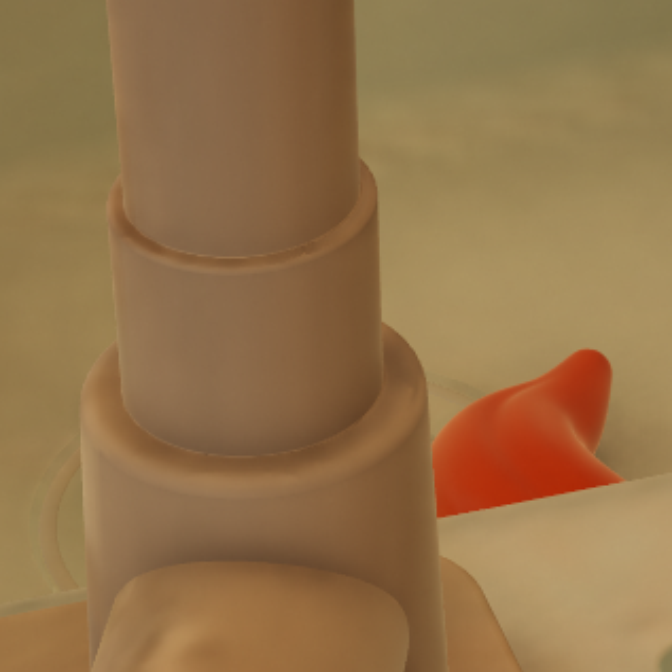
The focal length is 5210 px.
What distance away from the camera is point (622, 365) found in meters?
0.617

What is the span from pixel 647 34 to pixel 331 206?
10.31 inches

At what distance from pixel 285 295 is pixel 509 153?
252 millimetres

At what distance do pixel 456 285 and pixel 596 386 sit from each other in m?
0.043

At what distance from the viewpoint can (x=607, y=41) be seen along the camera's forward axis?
663 mm

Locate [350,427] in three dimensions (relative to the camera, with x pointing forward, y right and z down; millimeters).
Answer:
(417, 1, 7)

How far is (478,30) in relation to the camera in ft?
2.158

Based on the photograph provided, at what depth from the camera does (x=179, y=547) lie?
41.6 centimetres

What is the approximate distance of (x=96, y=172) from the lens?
65.2 centimetres

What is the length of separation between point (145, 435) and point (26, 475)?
0.188 m

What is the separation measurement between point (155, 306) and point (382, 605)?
3.2 centimetres

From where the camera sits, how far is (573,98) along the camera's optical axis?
66.3cm

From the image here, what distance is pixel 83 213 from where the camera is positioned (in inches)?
25.56

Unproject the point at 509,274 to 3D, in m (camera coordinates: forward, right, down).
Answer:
(0.634, 0.021, -0.007)

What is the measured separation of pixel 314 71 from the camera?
15.70 inches

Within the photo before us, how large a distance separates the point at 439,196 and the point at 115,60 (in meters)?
0.248

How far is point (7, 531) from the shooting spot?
595mm

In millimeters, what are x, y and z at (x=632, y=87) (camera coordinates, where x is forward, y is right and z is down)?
(664, 38, -32)
